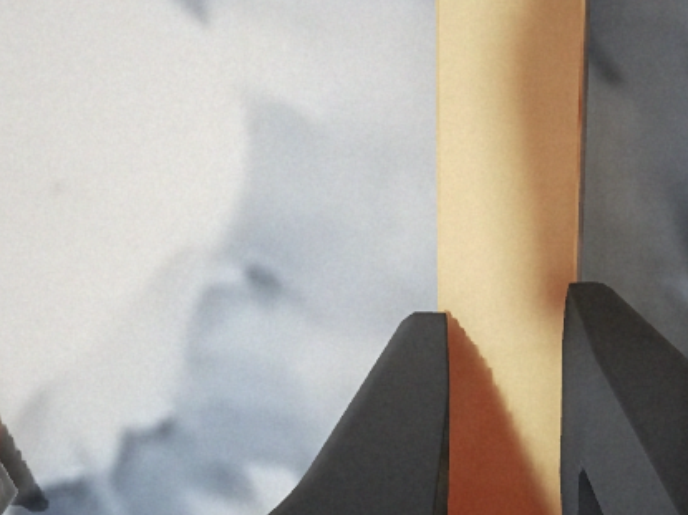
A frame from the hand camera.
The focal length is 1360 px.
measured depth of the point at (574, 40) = 102 millimeters.
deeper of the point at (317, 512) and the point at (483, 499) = The point at (483, 499).
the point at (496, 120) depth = 103 millimeters.
